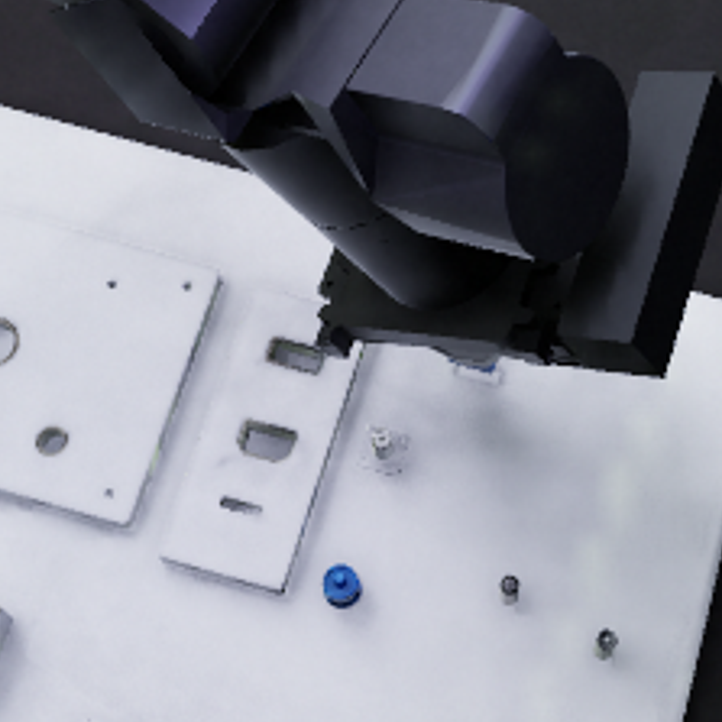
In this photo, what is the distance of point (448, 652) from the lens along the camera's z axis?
699mm

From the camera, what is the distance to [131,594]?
2.343 ft

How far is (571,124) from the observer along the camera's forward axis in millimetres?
480

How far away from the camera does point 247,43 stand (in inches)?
19.85

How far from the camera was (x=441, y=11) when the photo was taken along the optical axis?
475 millimetres

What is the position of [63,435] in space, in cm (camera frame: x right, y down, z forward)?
(-11.6, 2.9, 72.8)

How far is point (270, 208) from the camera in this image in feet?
2.51

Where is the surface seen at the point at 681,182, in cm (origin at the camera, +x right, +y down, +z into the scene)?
(9.3, -5.2, 52.3)

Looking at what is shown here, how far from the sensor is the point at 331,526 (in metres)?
0.72

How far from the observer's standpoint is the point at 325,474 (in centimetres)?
72.6

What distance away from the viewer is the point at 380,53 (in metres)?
0.48

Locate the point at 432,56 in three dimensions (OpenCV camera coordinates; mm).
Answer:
(18, -79, 467)
